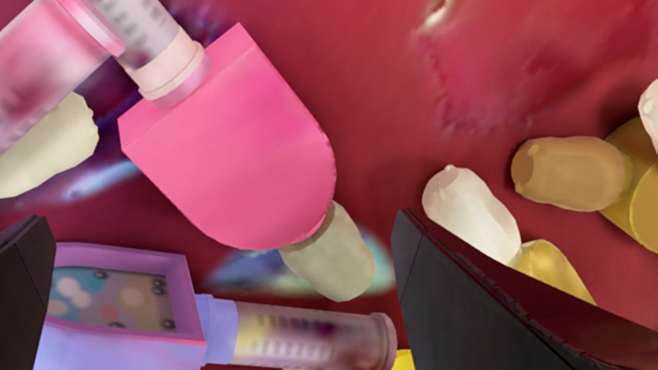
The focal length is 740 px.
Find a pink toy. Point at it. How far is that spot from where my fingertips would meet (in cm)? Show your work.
Where the fingertips would meet: at (220, 204), depth ≈ 14.4 cm
Pink toy: at (206, 119), depth ≈ 21.6 cm
Forward = object depth - fingertip depth = 21.6 - 14.4 = 7.2 cm
Right of the fingertips ≈ -0.7 cm
Down from the fingertips ≈ -1.7 cm
Straight-line distance = sqrt(forward^2 + right^2 + down^2) = sqrt(7.2^2 + (-0.7)^2 + (-1.7)^2) = 7.4 cm
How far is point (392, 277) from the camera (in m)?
0.288
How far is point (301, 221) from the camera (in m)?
0.237
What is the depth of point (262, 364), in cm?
24.7
